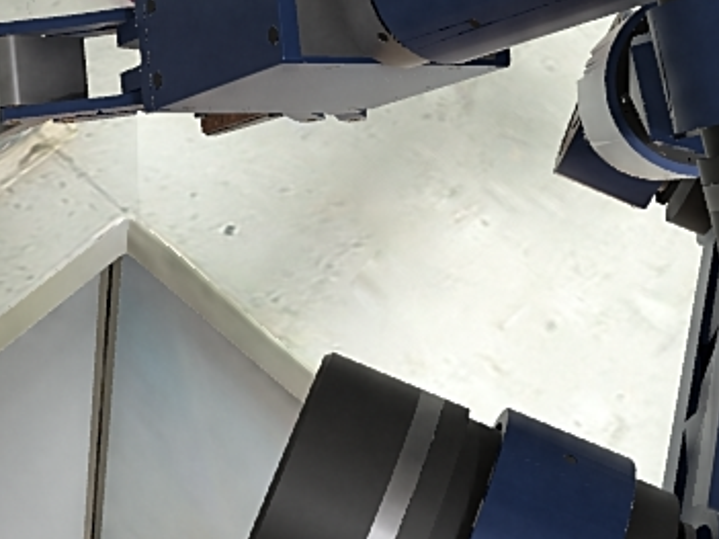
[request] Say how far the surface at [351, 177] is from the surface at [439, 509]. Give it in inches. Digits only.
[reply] 25.6
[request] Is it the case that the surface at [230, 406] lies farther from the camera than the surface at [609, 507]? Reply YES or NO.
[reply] YES
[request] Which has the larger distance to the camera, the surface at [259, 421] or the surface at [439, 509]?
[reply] surface at [259, 421]
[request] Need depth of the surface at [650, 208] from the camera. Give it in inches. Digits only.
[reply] 47.4
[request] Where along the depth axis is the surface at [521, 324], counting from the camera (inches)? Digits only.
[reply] 45.2
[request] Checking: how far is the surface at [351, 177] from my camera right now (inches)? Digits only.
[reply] 46.7
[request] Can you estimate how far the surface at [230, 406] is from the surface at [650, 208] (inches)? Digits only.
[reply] 11.1
